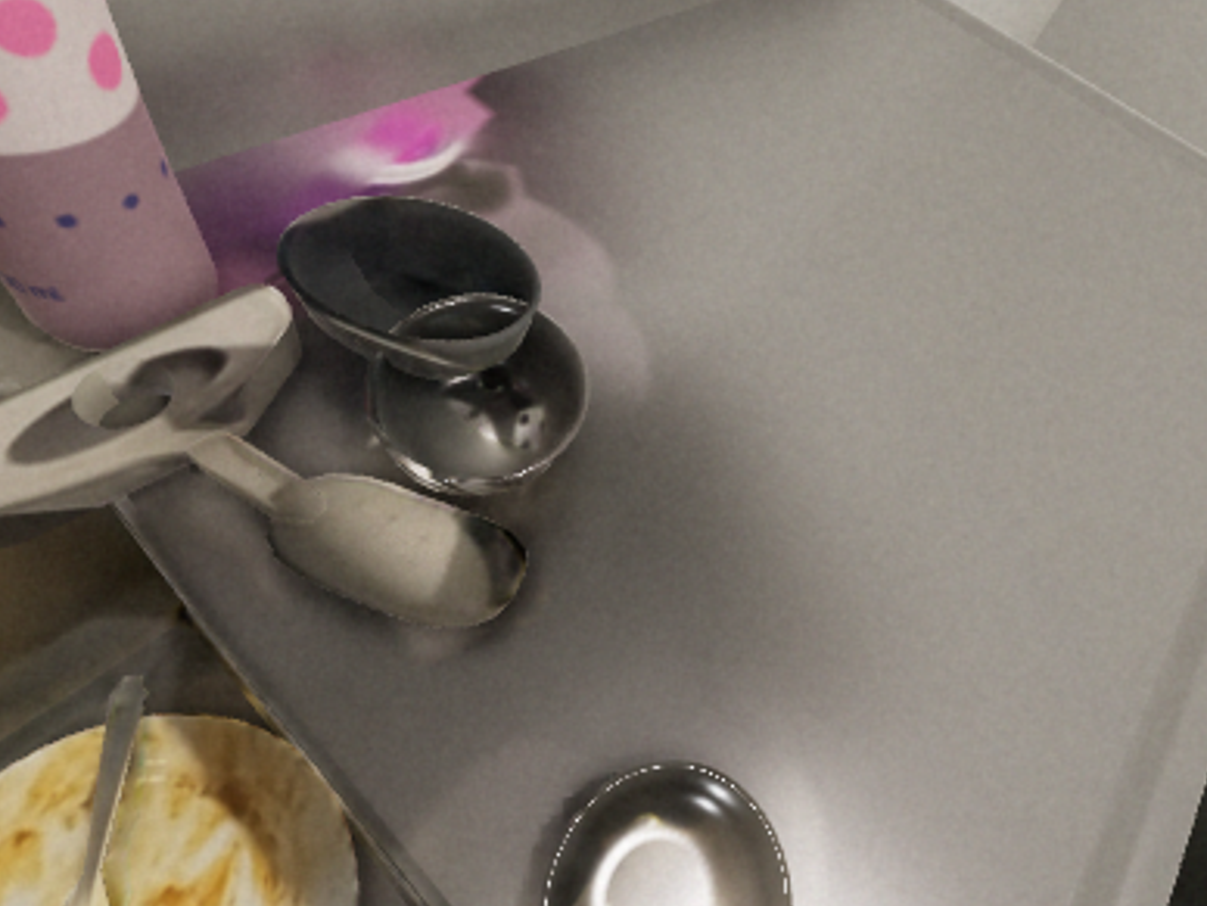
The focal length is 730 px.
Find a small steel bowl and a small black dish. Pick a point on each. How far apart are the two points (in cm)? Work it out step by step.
Small steel bowl: at (437, 437), depth ≈ 33.0 cm
Small black dish: at (387, 269), depth ≈ 37.3 cm
Offset across the image ≈ 9.3 cm
Depth offset = 37.3 − 33.0 = 4.3 cm
Straight-line distance = √(offset across the image² + depth offset²) = √(9.3² + 4.3²) = 10.2 cm
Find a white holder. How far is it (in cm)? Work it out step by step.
Position in the image: (54, 459)
Opposite edges: (84, 361), (142, 488)
Span in the image = √((142 − 84)² + (488 − 361)²) = 140 px
Actual span ≈ 5.5 cm
Depth = focal length × actual span ÷ span in the image = 730 × 5.5 ÷ 140 = 28.7 cm
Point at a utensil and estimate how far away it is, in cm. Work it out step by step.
Position in the image: (331, 543)
Opposite edges: (230, 490), (514, 594)
Span in the image = √((514 − 230)² + (594 − 490)²) = 302 px
Actual span ≈ 12.1 cm
Depth = focal length × actual span ÷ span in the image = 730 × 12.1 ÷ 302 = 29.2 cm
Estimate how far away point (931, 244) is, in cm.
50.6
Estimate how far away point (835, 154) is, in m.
0.54
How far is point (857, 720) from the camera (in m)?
0.30
